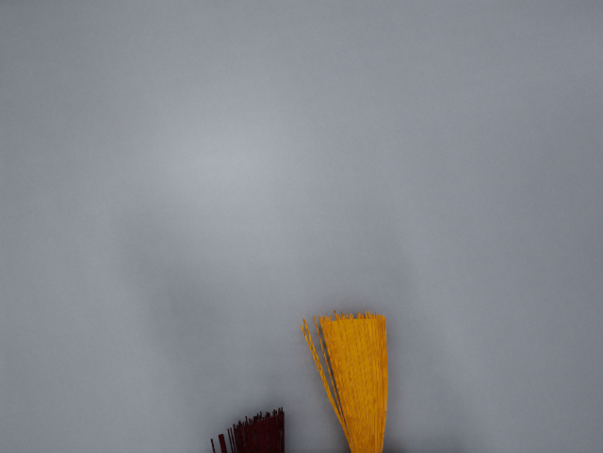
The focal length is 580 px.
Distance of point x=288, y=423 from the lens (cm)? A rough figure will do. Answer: Roughly 22 centimeters.
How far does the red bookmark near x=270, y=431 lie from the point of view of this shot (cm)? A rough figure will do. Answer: Close to 21 centimeters.
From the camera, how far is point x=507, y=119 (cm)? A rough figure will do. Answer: Its depth is about 24 centimeters.
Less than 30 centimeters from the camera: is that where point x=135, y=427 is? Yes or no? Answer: yes
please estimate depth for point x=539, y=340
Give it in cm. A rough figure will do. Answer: The depth is 23 centimeters.
